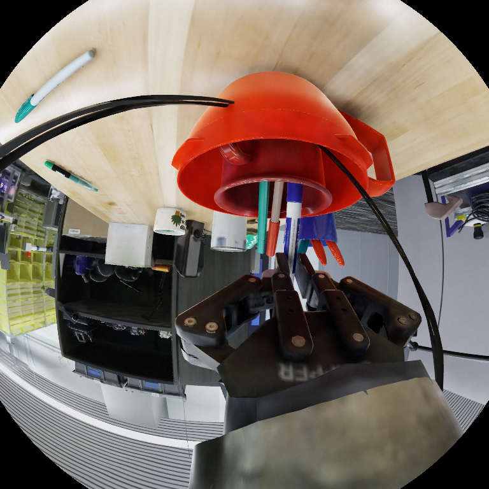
Lining up with the green pen seen at (265, 198) — what's the left/right and up/down move for the gripper (cm)? No need to be exact.
Answer:
left 2 centimeters / up 5 centimeters
Tell me if the white plant pot seen at (172, 215) is further right than the fingers.
Answer:
no
What's the approach distance from the fingertips to the white plant pot seen at (172, 215) (cm)? No need to be exact.
Answer:
about 28 centimeters
Camera-to-green pen seen at (265, 198) range (cm)? No need to be exact.
Answer:
about 17 centimeters
